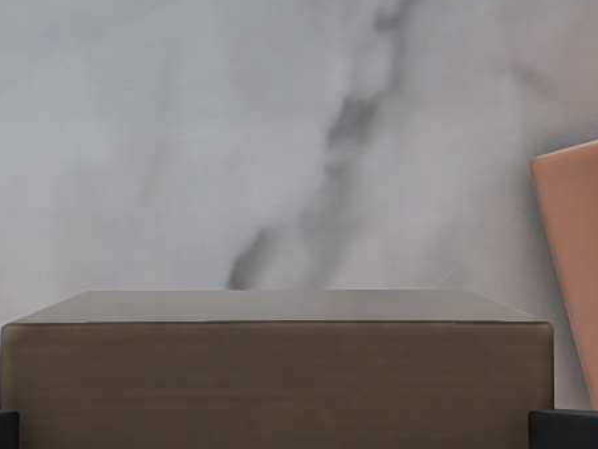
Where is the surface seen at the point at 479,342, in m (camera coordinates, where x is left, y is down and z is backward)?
(-0.018, 0.012, -0.129)

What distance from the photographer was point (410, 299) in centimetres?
16.1

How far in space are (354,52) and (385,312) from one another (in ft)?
0.648

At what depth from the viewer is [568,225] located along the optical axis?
0.298 metres

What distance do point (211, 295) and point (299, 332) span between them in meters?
0.045

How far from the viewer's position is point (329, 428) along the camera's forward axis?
0.421ft

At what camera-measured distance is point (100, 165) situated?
1.078 ft

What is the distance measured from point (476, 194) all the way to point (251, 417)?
210 mm

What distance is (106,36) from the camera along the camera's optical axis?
1.077ft

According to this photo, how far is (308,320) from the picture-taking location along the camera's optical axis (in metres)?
0.129

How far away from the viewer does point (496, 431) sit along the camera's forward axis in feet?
0.422

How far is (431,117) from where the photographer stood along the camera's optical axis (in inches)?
12.97

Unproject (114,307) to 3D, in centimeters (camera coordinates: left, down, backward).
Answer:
(2.1, 1.0, -14.9)

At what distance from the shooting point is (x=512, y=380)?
0.129 metres

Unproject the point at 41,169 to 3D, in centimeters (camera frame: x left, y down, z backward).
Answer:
(6.7, -1.4, -32.9)
